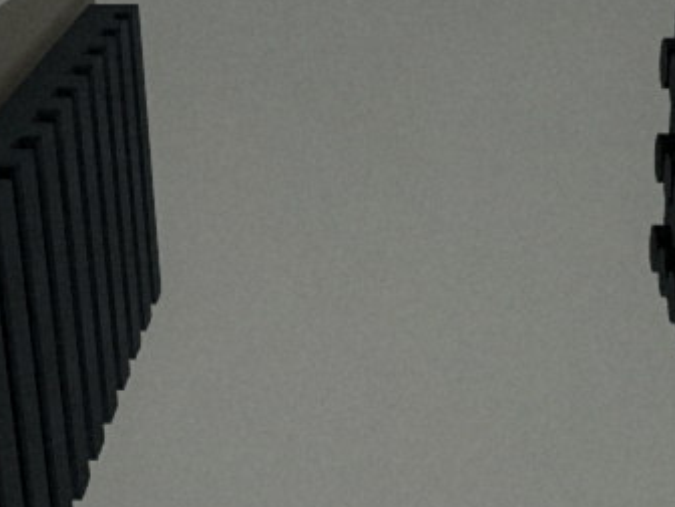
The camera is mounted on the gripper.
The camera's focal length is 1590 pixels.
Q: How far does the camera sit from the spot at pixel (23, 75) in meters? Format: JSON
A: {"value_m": 0.082}
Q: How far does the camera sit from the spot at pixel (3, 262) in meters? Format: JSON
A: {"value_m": 0.066}
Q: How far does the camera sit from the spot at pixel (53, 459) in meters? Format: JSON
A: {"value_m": 0.074}
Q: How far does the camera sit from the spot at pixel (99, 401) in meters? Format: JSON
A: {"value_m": 0.085}
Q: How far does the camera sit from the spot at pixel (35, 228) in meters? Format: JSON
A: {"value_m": 0.071}
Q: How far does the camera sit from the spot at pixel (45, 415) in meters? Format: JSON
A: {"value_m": 0.073}
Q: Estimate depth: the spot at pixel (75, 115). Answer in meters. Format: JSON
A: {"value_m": 0.081}
